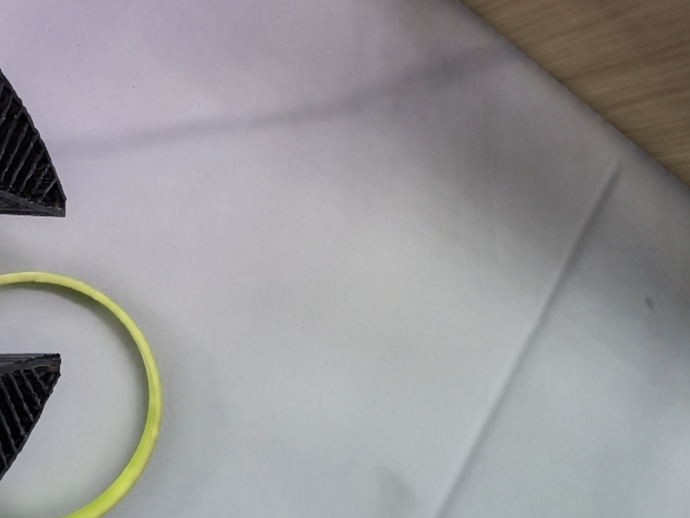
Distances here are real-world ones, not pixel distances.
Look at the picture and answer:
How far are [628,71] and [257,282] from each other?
0.443 feet

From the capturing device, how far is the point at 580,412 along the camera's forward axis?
1.030ft

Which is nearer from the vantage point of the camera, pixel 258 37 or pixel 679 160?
pixel 258 37

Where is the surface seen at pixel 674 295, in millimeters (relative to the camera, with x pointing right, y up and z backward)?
(122, -14, -333)

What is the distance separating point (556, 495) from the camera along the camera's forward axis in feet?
1.01

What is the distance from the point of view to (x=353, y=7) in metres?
0.28

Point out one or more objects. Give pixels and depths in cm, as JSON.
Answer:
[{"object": "yellow wristband", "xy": [91, 513], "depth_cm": 23.5}]

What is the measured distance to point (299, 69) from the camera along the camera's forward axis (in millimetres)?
272

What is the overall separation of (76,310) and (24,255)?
0.02 m

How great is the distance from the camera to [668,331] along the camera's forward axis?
33.1 cm

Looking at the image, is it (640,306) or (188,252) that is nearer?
(188,252)

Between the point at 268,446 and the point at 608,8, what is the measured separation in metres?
0.16

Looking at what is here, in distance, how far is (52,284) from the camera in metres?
0.24

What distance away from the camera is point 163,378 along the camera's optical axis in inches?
9.98

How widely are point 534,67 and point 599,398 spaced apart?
0.12 meters

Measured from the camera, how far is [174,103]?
256mm

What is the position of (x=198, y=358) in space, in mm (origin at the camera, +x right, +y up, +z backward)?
(-42, -28, -258)

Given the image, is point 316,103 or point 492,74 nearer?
point 316,103
